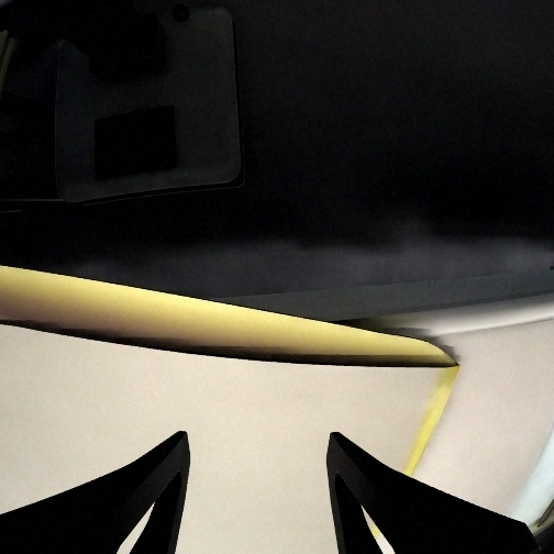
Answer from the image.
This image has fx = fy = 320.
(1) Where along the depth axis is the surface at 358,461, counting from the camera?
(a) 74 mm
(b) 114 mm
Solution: (a)
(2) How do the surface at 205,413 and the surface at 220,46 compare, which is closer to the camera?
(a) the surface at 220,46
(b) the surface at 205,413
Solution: (b)
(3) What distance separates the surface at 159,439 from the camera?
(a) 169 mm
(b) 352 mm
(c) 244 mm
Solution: (a)
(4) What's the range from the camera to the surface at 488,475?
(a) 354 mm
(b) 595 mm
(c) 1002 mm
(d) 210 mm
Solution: (d)
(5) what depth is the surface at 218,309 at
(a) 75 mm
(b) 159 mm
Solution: (b)
